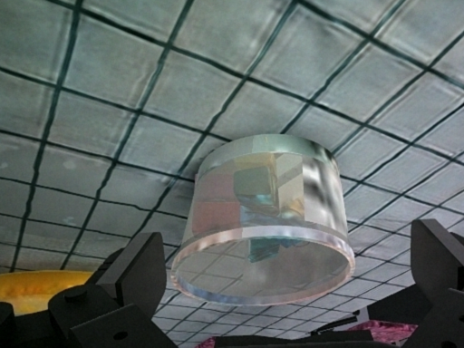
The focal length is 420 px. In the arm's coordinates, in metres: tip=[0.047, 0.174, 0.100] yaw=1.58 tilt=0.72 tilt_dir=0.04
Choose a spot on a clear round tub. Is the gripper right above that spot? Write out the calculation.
Clear round tub: pixel (268, 180)
Going straight down, the gripper lands at: (273, 74)
Gap right in the image ≈ -0.006 m
Gap up in the image ≈ -0.041 m
Image right, in the arm's axes = (cos(yaw), sin(yaw)) = (cos(1.58), sin(1.58)) = (-0.009, 1.000)
Image up, in the arm's axes = (-sin(yaw), cos(yaw)) = (-1.000, -0.009)
Move = gap right × image right + gap up × image up = -0.006 × (-0.009, 1.000) + (-0.041) × (-1.000, -0.009) = (0.041, -0.006) m
Target = tip + move = (0.047, 0.174) + (0.041, -0.006) = (0.088, 0.168) m
Distance to move = √(0.041² + (-0.006)²) = 0.041 m
Lined up (within 0.02 m)? 0.041 ≥ 0.02, so no
